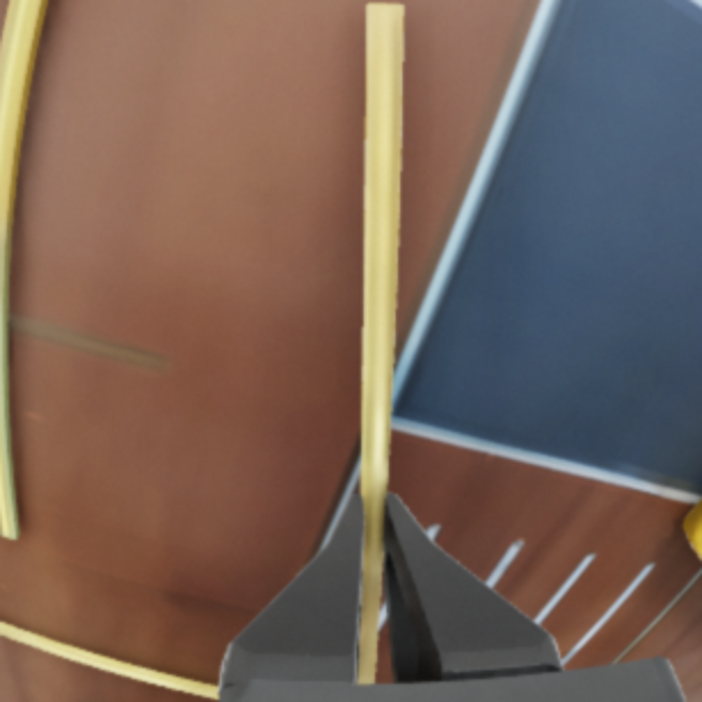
sensor-to-yellow rod at pixel (385,106) distance - 10.2 centimeters.
the surface at (362,643) depth from viewpoint - 17.5 centimeters.
front-most of the surface at (524,293), the surface at (426,593) - The surface at (426,593).
farther object (the surface at (556,371) | the surface at (618,33)) - The surface at (556,371).
measured depth of the surface at (426,206) - 14.0 centimeters.
the surface at (197,323) camera range - 15.3 centimeters.
